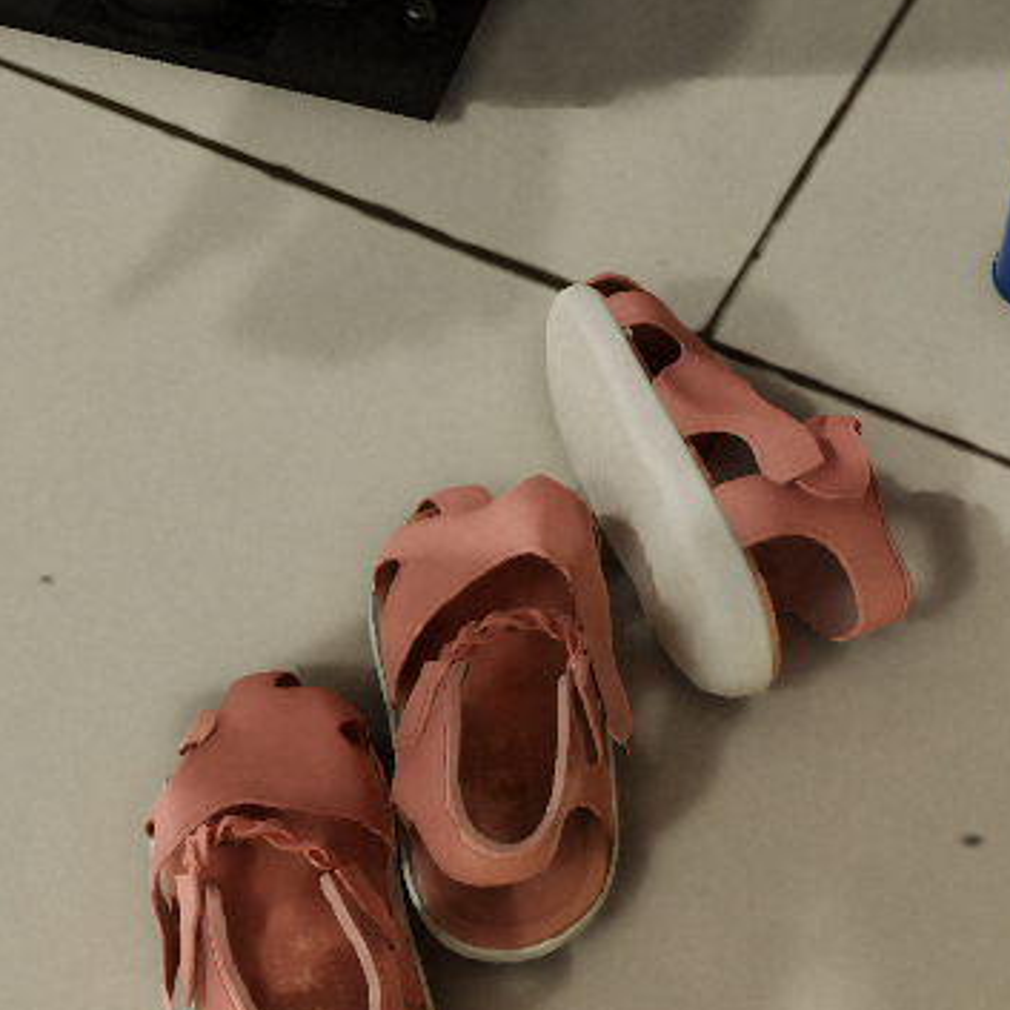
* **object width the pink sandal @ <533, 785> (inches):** 2.6
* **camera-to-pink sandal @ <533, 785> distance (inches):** 24.2
